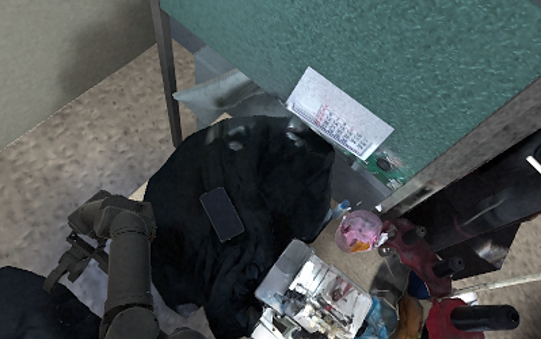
Input: Find which of the point at (278, 113) and the point at (214, 179) lies farther from the camera.
Output: the point at (278, 113)
Input: The white sewing machine near (301, 294) nearer to the lens than the point at (201, 153)? Reply YES or NO.
Output: YES
Input: How far from the white sewing machine near (301, 294) is the point at (199, 267)?
Output: around 308 millimeters
